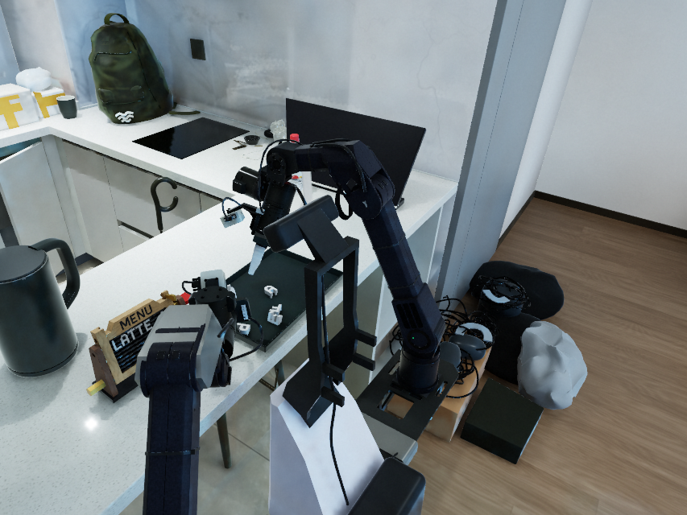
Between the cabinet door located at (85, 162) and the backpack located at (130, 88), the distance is 0.39 m.
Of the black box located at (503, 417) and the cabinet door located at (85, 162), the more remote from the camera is the cabinet door.
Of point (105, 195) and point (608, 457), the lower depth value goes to point (608, 457).
